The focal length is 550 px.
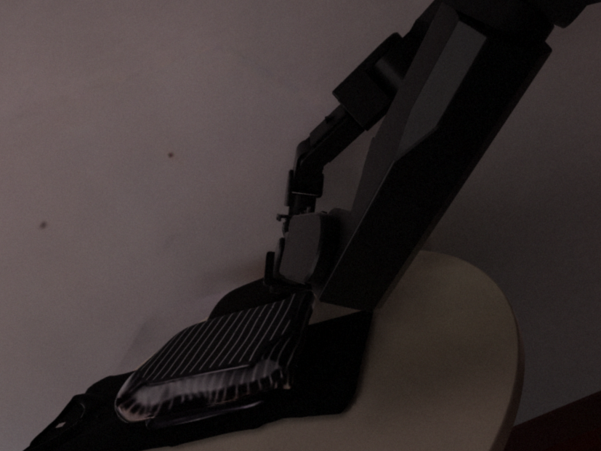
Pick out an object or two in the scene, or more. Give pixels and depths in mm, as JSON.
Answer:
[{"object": "black polo shirt", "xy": [336, 355], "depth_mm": 794}]

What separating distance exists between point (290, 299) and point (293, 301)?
0.011 meters

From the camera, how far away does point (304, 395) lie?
2.423 ft

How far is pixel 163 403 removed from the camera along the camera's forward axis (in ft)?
2.634

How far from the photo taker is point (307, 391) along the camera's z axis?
744 mm

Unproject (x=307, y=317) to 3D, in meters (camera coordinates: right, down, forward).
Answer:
(0.010, 0.139, 0.834)

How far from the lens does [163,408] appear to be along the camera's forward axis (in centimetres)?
80.4

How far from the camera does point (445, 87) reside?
445 millimetres

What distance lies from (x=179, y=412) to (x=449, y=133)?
0.590 metres

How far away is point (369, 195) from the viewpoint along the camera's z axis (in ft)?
1.712

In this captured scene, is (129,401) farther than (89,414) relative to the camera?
No

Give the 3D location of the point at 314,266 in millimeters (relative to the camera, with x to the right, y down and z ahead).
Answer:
(15, 43, 580)

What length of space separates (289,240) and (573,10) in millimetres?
422

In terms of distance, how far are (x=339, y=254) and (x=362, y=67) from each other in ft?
1.927

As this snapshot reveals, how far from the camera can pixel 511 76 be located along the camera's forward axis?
431 millimetres

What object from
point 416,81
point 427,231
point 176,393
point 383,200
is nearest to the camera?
point 416,81

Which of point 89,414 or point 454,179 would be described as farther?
point 89,414

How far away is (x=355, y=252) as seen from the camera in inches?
21.86
